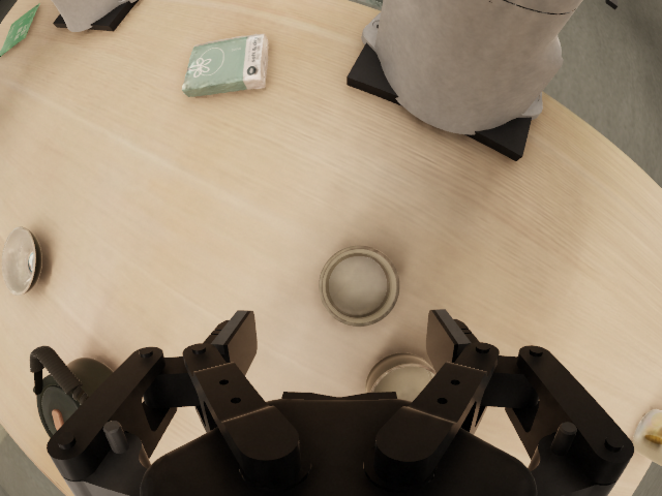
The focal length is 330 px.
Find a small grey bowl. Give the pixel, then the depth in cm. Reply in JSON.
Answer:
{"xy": [27, 257], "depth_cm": 27.5}

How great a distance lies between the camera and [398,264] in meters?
0.263

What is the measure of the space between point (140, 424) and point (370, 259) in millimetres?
207

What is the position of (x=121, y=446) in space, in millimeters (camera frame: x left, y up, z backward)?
(52, -49, -60)

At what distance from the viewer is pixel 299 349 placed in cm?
26.0

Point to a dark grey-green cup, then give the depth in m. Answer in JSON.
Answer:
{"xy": [355, 286], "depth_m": 0.259}

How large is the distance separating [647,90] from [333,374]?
6.357ft

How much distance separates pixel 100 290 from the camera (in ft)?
0.895

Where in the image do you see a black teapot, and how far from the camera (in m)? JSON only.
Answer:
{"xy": [84, 379], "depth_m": 0.216}

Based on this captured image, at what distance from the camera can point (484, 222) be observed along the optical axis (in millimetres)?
263

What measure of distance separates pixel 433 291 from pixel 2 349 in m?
0.529

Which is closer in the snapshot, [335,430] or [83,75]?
[335,430]

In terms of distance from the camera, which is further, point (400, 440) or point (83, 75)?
point (83, 75)

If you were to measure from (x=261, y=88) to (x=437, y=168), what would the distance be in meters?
0.176

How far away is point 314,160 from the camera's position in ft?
0.902

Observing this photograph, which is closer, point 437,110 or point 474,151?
point 437,110

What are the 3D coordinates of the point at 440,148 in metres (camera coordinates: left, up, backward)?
(-0.095, 0.087, -0.271)

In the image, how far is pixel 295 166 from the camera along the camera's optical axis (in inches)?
10.83

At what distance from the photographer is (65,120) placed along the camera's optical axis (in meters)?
0.297

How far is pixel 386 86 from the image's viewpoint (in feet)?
0.865
